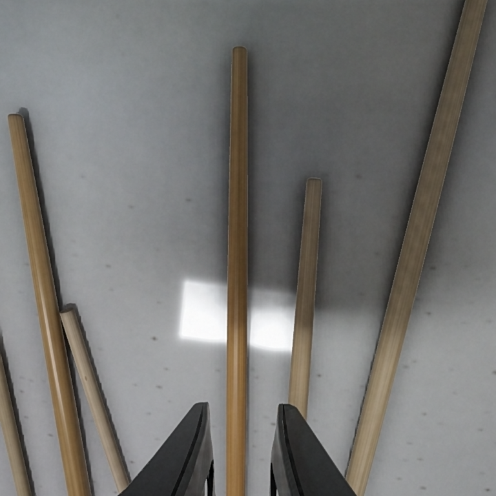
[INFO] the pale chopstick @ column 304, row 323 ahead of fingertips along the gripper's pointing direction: 34 mm
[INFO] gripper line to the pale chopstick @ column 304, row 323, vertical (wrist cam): 8 mm up
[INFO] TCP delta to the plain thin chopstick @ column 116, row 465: 48 mm left, then 56 mm down, then 37 mm forward
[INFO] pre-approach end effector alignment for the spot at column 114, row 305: 45 mm left, then 7 mm up
